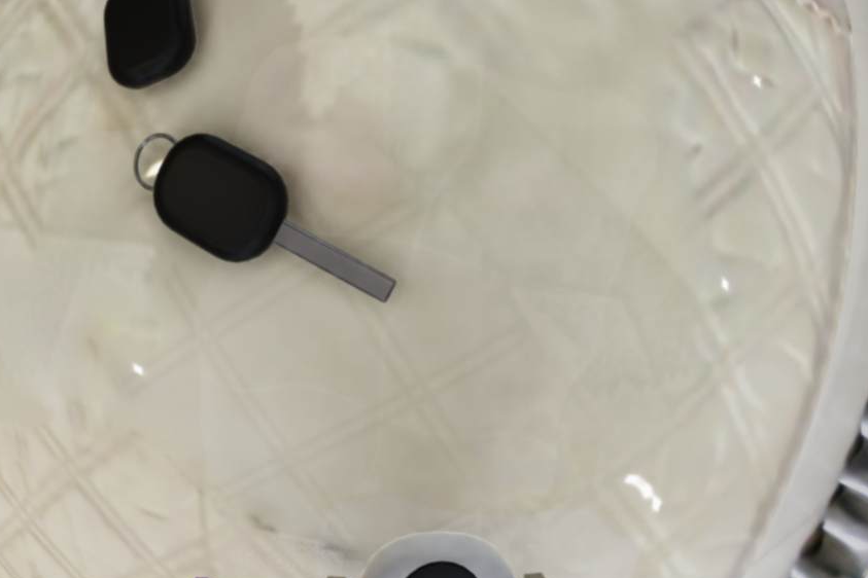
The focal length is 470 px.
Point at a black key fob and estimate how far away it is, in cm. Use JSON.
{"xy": [194, 183], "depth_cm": 10.1}
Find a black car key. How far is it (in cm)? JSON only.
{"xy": [157, 49], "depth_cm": 9.7}
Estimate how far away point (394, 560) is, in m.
0.079
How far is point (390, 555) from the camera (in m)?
0.080
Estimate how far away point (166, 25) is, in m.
0.097
